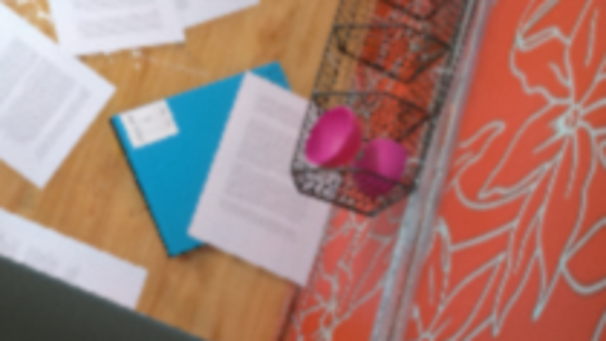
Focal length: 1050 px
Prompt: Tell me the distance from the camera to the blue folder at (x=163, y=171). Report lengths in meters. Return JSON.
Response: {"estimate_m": 1.62}

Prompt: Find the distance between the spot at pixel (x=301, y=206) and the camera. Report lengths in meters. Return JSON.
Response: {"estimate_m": 1.70}

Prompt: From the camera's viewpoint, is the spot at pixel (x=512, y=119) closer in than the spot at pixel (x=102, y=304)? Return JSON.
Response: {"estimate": false}

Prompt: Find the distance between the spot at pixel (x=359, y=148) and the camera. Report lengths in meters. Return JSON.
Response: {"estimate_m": 1.37}

